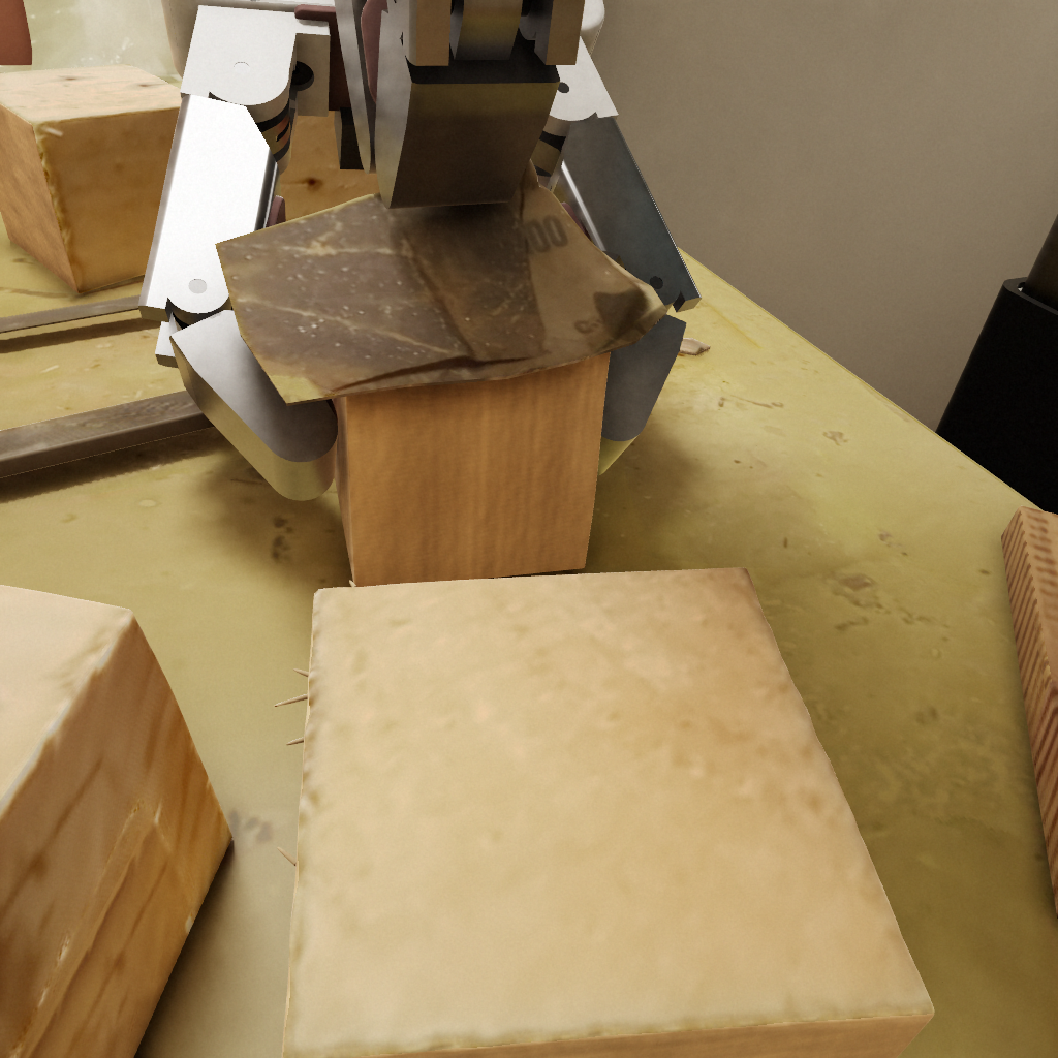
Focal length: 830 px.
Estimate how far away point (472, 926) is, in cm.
10.0
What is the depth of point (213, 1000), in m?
0.16
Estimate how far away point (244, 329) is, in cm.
20.8
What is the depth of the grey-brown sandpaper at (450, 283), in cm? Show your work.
True size ≈ 10.4 cm
Opposite edges: (238, 329), (602, 251)
Apparent size = √((602 - 238)² + (329 - 251)²) = 372 px
Distance = focal length · true size / apparent size = 830 · 10.4 / 372 = 23.2 cm
